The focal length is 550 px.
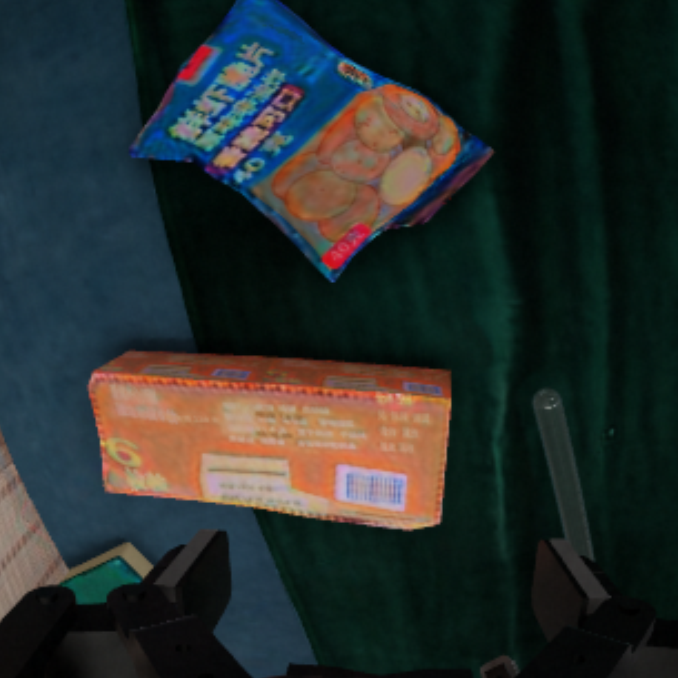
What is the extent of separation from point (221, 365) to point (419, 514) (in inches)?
5.99

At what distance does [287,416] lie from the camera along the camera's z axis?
0.313 meters

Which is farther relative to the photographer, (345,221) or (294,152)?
(345,221)

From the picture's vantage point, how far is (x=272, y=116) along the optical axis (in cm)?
26.9

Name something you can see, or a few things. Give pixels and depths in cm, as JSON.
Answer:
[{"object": "blue snack bag", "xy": [256, 83], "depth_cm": 26.8}, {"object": "orange cardboard box", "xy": [258, 412], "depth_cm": 31.4}, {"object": "glass tube", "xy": [552, 403], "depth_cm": 32.2}]

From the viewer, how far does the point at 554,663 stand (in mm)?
68

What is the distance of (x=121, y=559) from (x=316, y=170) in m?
0.317

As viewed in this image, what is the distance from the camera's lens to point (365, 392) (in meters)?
0.305

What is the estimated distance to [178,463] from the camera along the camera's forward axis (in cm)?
32.8

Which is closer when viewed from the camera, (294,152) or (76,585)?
(294,152)

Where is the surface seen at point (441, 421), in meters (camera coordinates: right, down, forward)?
(0.058, 0.046, 0.306)

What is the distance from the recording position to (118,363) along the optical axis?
0.332 m

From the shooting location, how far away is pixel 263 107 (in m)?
0.270

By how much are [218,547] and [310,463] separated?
18.8cm

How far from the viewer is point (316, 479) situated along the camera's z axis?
1.059 feet

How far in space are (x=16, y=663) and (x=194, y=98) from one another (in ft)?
0.938

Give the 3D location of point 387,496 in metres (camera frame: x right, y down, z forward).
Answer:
(0.029, 0.095, 0.322)

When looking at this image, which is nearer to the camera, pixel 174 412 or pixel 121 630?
pixel 121 630
